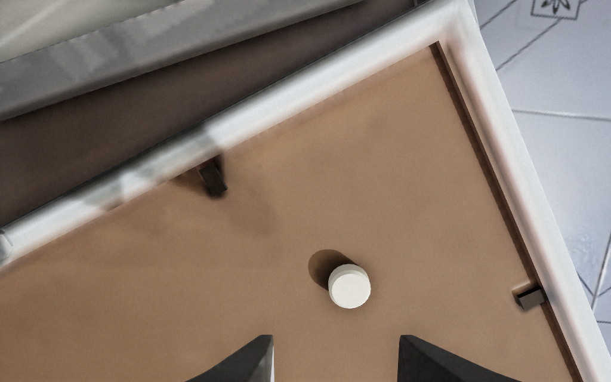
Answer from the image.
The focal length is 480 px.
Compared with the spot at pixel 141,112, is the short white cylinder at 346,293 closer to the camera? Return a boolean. True
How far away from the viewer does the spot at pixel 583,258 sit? Roughly 42 inches.
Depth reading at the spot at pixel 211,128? Roughly 5 inches.
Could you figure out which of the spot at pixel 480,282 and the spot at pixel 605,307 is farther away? The spot at pixel 605,307.
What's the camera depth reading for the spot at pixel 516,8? Roughly 37 inches.
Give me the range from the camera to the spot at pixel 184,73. Roughly 6 inches.
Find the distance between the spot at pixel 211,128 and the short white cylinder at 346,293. Roughly 2 inches.
